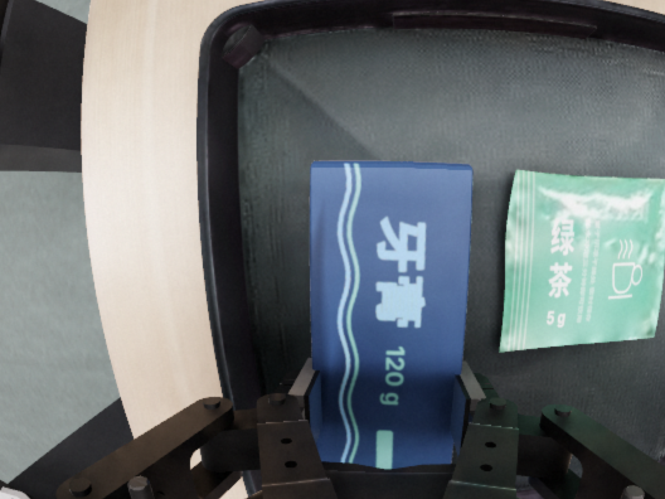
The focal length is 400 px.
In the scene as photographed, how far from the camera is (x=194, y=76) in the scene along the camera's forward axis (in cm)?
20.7

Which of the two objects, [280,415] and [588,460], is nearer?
[588,460]

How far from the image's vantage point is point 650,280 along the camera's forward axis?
167 mm

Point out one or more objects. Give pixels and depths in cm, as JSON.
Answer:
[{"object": "dark blue box", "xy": [370, 211], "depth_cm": 12.7}, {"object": "green sachet", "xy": [566, 258], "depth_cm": 17.1}]

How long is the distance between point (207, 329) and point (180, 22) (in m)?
0.182

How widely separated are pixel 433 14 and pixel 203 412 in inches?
7.28

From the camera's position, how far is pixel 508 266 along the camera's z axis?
179 mm

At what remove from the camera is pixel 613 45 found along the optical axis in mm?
159

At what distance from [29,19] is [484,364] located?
0.456 meters

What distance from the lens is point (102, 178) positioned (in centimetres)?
22.5

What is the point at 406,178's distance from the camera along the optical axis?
124 mm

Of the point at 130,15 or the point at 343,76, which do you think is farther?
the point at 130,15

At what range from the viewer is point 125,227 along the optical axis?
0.737 ft

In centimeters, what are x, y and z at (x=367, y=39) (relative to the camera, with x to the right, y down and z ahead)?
(1.5, -10.5, 18.4)

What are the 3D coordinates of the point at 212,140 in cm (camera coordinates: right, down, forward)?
(-5.5, -5.0, 17.4)

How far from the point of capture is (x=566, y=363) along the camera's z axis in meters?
0.184

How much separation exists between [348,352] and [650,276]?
0.168 metres
